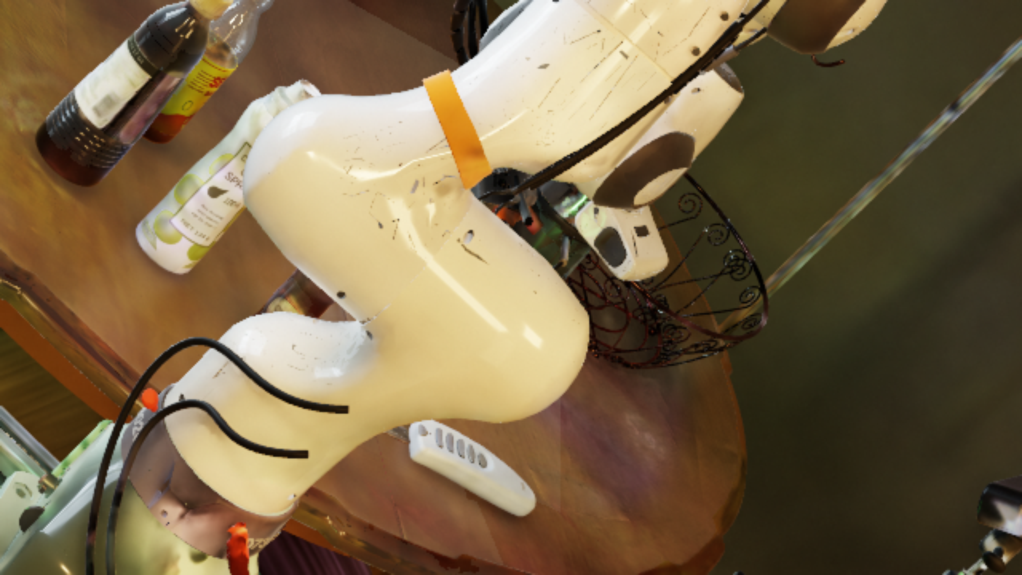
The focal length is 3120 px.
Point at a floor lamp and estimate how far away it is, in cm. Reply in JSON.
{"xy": [805, 249], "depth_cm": 347.1}
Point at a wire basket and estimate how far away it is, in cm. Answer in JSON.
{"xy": [650, 297], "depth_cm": 295.8}
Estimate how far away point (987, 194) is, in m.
3.995
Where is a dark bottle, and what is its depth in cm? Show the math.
Pixel: (95, 144)
Edges: (54, 171), (197, 11)
Apparent size = √((197 - 54)² + (171 - 11)²) = 215 px
True size ≈ 18.5 cm
Distance from the camera = focal length × true size / apparent size = 3120 × 18.5 / 215 = 268.5 cm
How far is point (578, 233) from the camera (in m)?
2.531
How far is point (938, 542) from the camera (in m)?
4.109
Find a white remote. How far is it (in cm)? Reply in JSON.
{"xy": [468, 471], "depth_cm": 268.3}
